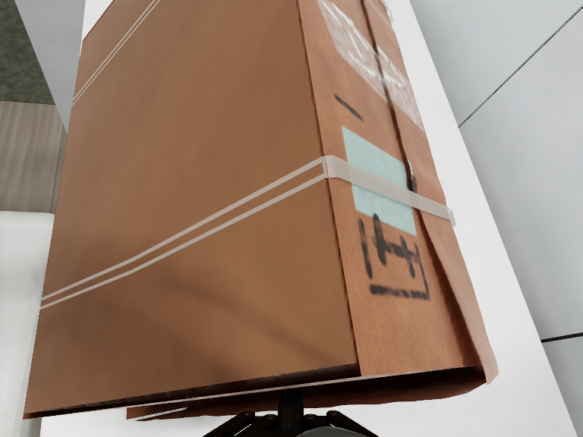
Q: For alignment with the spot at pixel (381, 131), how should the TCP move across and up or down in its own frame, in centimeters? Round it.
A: 5 cm to the right, then 14 cm up
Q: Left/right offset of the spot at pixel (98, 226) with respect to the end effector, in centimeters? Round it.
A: 14 cm to the left
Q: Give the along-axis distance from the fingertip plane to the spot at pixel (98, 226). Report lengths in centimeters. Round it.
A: about 7 cm
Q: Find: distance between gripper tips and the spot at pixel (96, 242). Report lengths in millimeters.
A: about 173 mm
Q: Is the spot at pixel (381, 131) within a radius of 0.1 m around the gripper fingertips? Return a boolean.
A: false
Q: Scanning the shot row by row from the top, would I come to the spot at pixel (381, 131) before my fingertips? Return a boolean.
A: true
